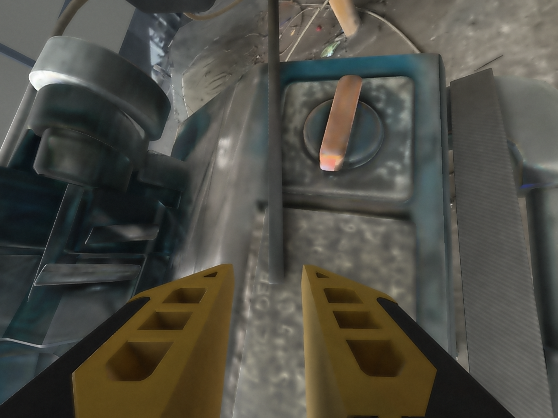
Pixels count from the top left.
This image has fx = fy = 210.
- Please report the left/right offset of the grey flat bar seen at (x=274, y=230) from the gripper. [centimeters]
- 0.3 cm to the right
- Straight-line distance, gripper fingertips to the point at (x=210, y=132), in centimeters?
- approximately 16.3 cm
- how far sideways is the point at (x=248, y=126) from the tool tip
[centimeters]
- 1.8 cm to the left
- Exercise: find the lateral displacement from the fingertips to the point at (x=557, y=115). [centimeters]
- 17.8 cm to the right
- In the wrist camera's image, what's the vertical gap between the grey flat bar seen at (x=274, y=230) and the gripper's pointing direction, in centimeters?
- 0.3 cm up
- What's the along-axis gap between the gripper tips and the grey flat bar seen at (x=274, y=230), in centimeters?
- approximately 2.7 cm
